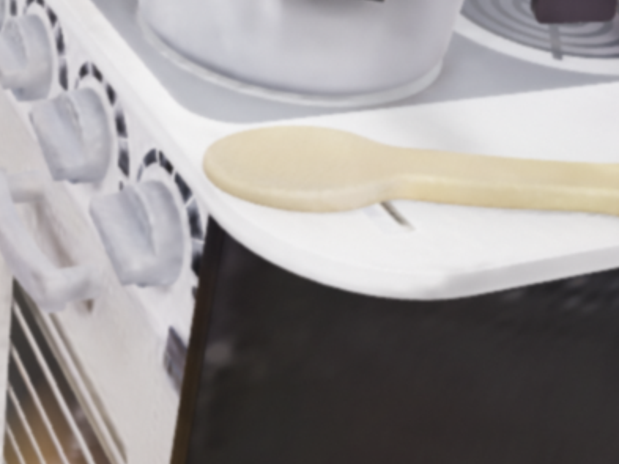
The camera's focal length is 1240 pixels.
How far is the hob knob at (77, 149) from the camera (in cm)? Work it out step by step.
Actual span ≈ 4.0 cm
Opposite edges: (60, 92), (87, 182)
Span in the image = √((87 − 60)² + (182 − 92)²) = 94 px
Distance = focal length × actual span / span in the image = 1240 × 4.0 / 94 = 52.8 cm
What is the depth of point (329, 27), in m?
0.41
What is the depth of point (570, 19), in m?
0.33
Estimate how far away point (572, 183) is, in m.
0.39
